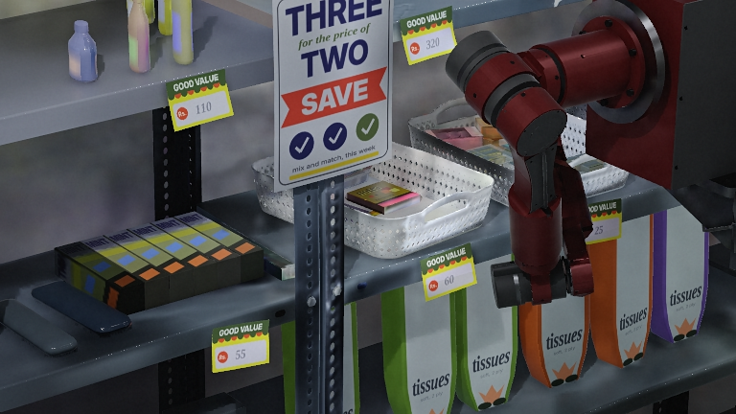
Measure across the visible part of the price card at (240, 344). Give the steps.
Physical span: about 6.6 cm
Endpoints: (237, 323), (244, 366)
Span in the image = sqrt((244 - 237)^2 + (366 - 323)^2) = 44 px
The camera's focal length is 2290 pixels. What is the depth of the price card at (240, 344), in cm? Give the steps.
Depth = focal length * physical span / span in the image = 2290 * 6.6 / 44 = 343.5 cm
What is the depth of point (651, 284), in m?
3.992
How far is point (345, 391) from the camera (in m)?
3.623
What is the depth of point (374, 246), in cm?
348.4
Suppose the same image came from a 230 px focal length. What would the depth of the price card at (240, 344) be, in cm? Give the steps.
Depth = focal length * physical span / span in the image = 230 * 6.6 / 44 = 34.5 cm
